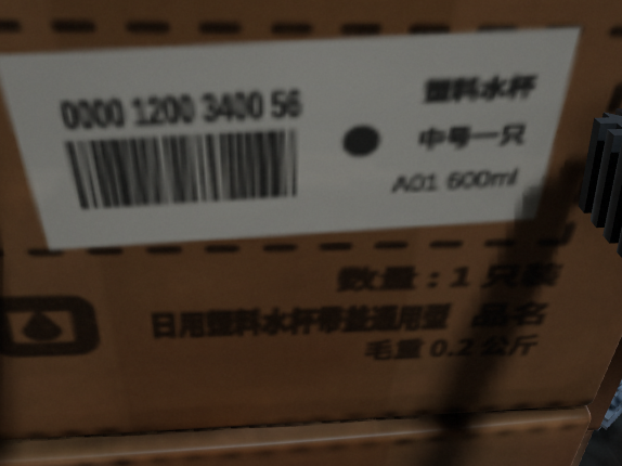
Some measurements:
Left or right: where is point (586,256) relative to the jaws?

Pretty sure it's right.

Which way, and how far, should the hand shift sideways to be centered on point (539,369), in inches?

Probably 1.8 in right.

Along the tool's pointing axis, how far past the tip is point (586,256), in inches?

0.6 in from the fingertips.

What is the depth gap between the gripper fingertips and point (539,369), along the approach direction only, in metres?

About 0.020 m.

